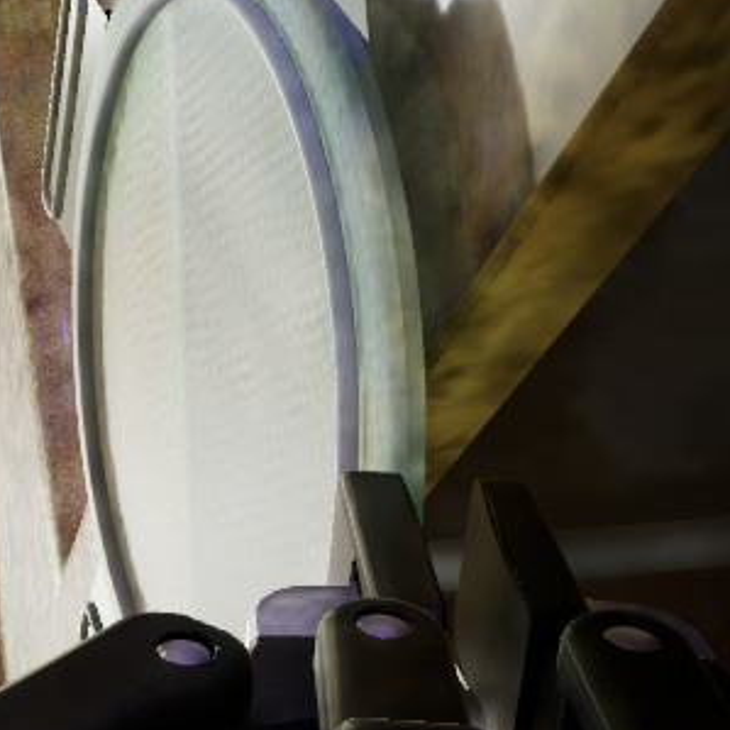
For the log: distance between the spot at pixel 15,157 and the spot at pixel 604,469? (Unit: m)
~0.350m.

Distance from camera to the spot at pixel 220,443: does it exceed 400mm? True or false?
False.

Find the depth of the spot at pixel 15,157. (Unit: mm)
~524mm.

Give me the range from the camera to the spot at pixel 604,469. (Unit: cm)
~23.7cm.

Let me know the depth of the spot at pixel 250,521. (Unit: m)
~0.212m.

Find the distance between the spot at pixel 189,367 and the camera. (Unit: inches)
~9.2in.

